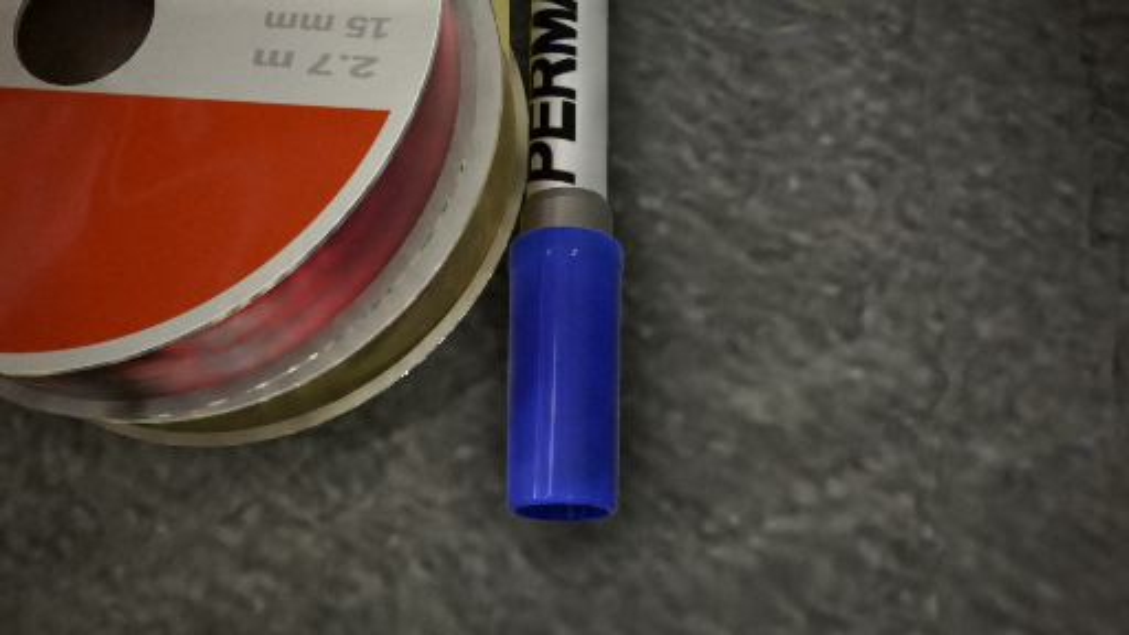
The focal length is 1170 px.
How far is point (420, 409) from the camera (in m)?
0.182
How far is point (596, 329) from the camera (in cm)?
16.6
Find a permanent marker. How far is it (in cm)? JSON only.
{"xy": [570, 142], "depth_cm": 17.7}
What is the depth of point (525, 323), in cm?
16.7
